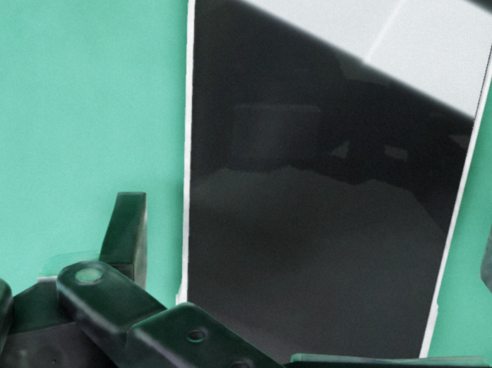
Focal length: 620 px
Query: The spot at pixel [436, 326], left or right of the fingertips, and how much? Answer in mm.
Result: Right 45 mm
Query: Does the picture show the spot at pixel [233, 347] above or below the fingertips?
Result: Below
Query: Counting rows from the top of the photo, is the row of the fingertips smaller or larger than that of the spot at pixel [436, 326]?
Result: Smaller
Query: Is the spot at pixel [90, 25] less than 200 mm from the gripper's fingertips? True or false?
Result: True
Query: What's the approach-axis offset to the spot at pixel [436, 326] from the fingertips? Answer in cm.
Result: 0.5 cm
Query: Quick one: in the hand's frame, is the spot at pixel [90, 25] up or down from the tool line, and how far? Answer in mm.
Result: Up 47 mm
